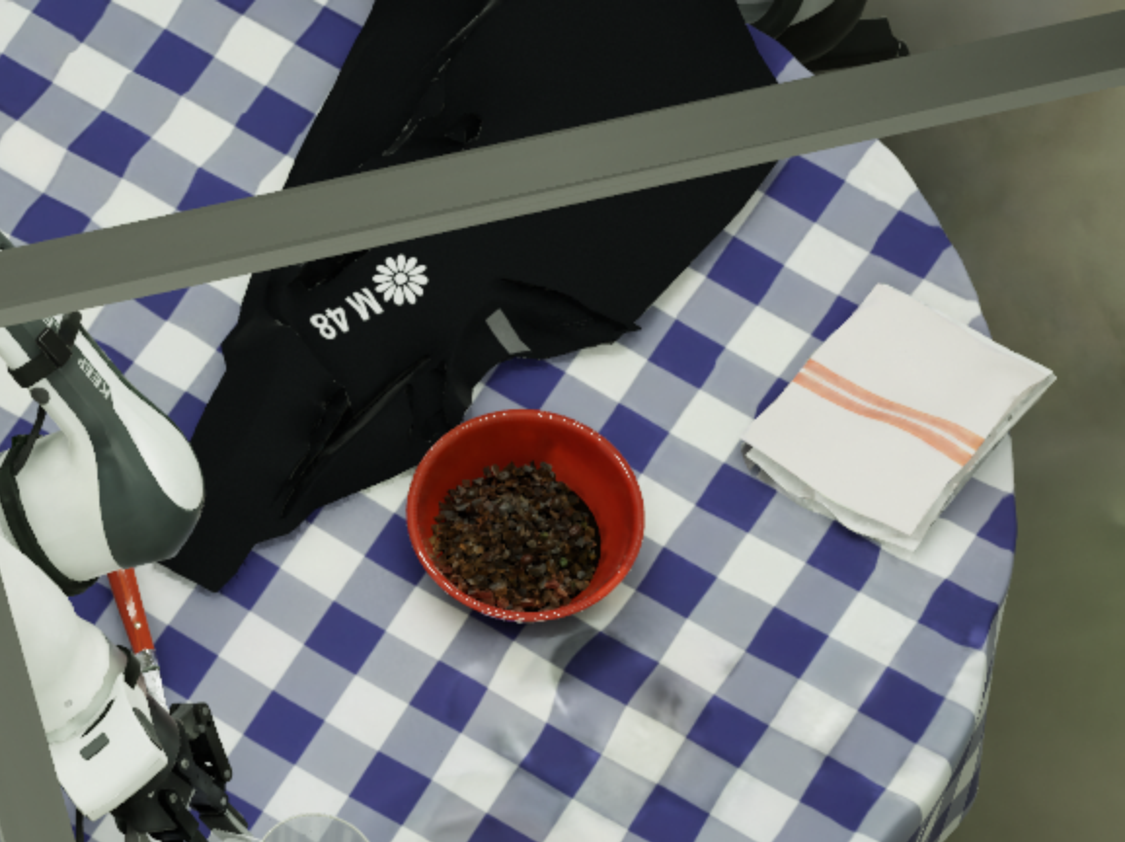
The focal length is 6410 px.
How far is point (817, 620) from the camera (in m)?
4.460
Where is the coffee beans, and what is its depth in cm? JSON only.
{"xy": [517, 507], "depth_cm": 446.7}
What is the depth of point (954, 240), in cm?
543.9
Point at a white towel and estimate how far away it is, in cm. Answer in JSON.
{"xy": [876, 402], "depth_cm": 450.3}
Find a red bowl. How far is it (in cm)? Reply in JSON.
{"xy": [466, 459], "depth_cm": 447.2}
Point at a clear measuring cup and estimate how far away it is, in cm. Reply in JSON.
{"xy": [301, 839], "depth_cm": 426.8}
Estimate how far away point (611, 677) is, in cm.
444.0
